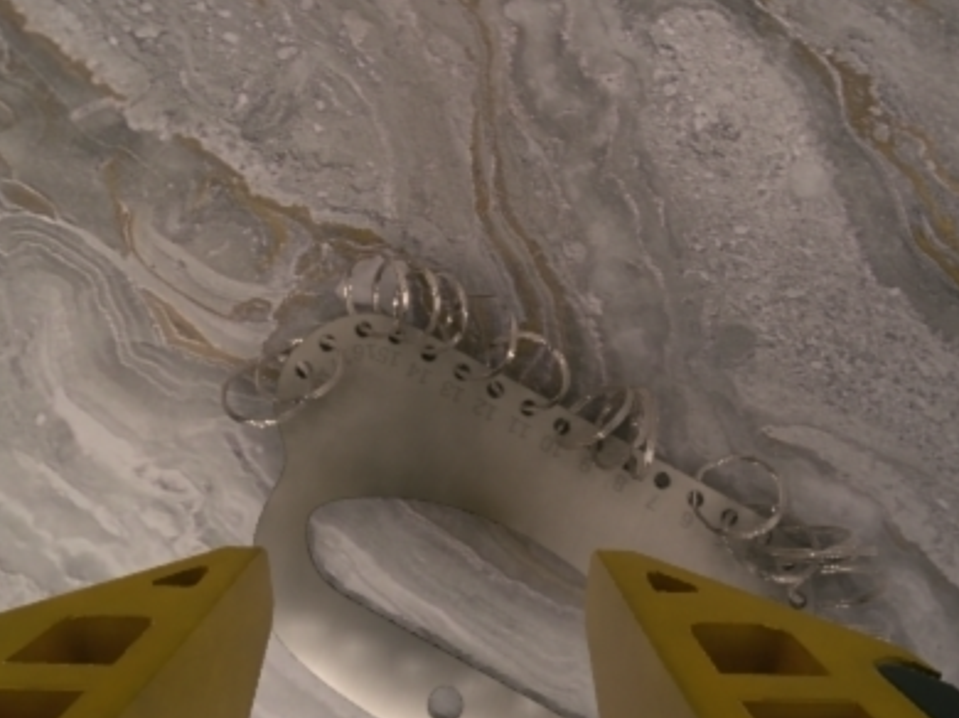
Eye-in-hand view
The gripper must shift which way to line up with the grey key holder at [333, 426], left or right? left
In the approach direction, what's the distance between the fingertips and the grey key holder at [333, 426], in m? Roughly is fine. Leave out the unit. 0.07
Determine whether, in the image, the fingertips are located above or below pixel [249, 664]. above
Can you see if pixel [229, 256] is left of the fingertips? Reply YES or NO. YES
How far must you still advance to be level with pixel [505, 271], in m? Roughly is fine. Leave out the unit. 0.10
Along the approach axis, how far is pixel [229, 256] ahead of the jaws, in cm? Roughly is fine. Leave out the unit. 9
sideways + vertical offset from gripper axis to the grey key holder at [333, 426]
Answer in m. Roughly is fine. 0.03 left, 0.02 down
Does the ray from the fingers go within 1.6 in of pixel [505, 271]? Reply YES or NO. YES
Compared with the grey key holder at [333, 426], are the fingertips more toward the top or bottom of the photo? bottom
